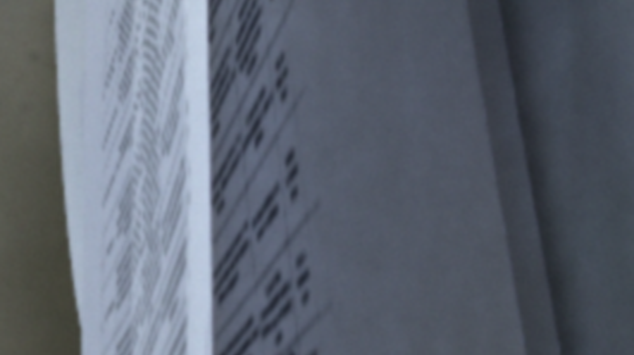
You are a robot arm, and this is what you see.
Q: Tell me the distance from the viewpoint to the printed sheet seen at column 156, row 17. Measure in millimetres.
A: Close to 282 mm.
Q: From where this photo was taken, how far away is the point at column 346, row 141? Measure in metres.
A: I'd say 0.203 m.
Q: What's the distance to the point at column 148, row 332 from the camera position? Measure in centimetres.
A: Approximately 28.0 cm.
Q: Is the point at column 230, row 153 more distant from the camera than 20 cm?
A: yes
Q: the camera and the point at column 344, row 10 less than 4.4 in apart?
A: no
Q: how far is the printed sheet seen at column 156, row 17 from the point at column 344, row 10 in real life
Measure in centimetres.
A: Close to 8.7 cm.
